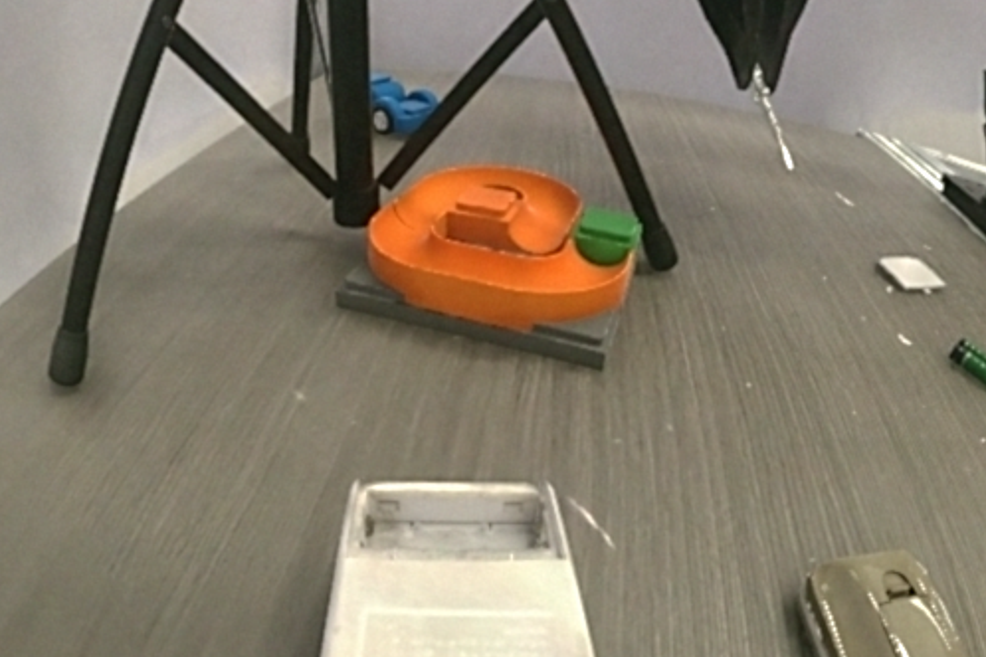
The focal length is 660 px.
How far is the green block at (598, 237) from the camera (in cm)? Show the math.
Real span: about 3.2 cm
Edge pixels: (573, 231), (637, 246)
Span in the image = sqrt((637 - 573)^2 + (246 - 231)^2) = 66 px
Distance from the camera = focal length * real span / span in the image = 660 * 3.2 / 66 = 32.0 cm
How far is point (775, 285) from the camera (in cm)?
33.9
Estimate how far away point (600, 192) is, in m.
0.431
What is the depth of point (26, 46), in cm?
32.6
